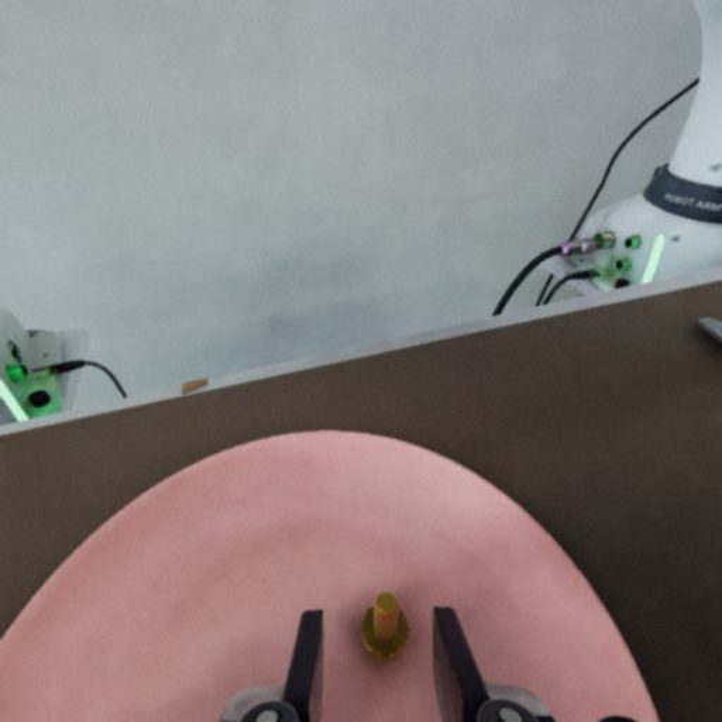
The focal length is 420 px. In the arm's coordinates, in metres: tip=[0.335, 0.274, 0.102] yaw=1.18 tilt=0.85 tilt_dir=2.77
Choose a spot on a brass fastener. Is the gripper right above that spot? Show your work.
Brass fastener: at (389, 635)
Where the gripper would land: (377, 674)
Error right in the image ≈ 0.005 m
Error up in the image ≈ 0.007 m
Image right, in the arm's axes = (cos(yaw), sin(yaw)) = (cos(1.18), sin(1.18)) = (0.381, 0.925)
Image up, in the arm's axes = (-sin(yaw), cos(yaw)) = (-0.925, 0.381)
Move = error right × image right + error up × image up = 0.005 × (0.381, 0.925) + 0.007 × (-0.925, 0.381) = (-0.005, 0.007) m
Goal = tip + move = (0.335, 0.274) + (-0.005, 0.007) = (0.330, 0.281) m
Distance to move = √((-0.005)² + 0.007²) = 0.009 m
Lined up (within 0.02 m)? 0.009 < 0.02, so yes
